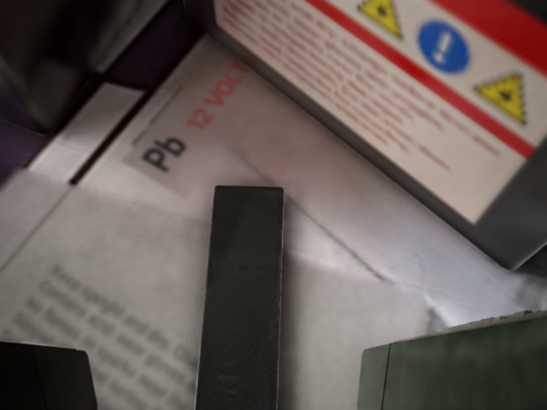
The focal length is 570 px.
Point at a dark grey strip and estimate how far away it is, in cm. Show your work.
Location: (243, 231)
Edges: (204, 297), (280, 299)
Apparent size = sqrt((280 - 204)**2 + (299 - 297)**2) = 76 px
Real size ~ 1.6 cm
Distance = focal length * real size / apparent size = 570 * 1.6 / 76 = 12.0 cm
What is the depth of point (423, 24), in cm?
9.8
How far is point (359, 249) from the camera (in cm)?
13.4
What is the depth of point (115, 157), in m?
0.145
